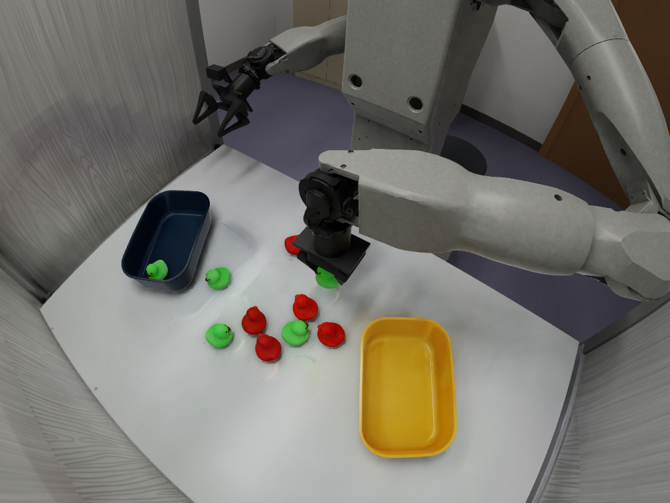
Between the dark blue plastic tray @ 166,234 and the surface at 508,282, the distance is one hundred fifty-seven centimetres.
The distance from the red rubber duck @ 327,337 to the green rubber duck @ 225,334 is nineteen centimetres.
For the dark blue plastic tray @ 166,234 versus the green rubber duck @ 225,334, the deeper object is the dark blue plastic tray.
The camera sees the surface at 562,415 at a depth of fifty-seven centimetres.
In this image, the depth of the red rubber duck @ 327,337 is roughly fifty-nine centimetres.
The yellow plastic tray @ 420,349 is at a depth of sixty centimetres.
